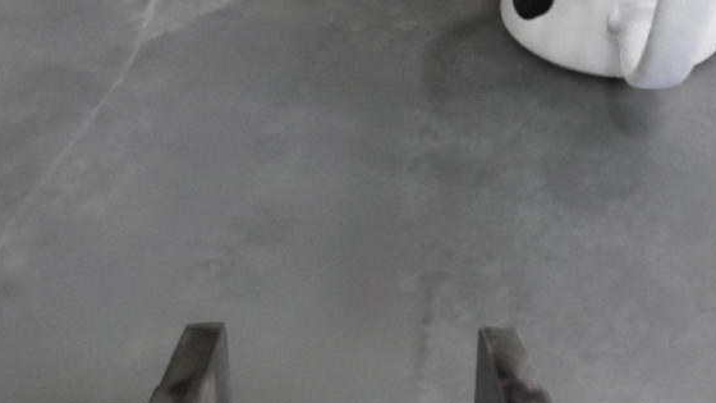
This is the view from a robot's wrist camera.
Measure the sideways offset of pixel x=5, y=292 from the jaws.
A: 0.102 meters to the right B: 0.102 meters to the left
B
How far do I shift left or right to line up with pixel x=76, y=282?
A: 0.082 meters to the right B: 0.082 meters to the left
B
Pixel x=708, y=9: does the gripper go up or down in its camera picture to point straight at it?
A: up B: down
A
Pixel x=708, y=9, relative to the gripper: left side or right side?
A: right B: left
A
How far away along the pointing direction is pixel x=708, y=9 from the gripper fingertips?
A: 0.127 meters B: 0.058 meters
A
How deep is pixel x=5, y=292 relative to the fingertips, in the gripper's pointing direction?
A: 0.048 meters B: 0.100 meters
B
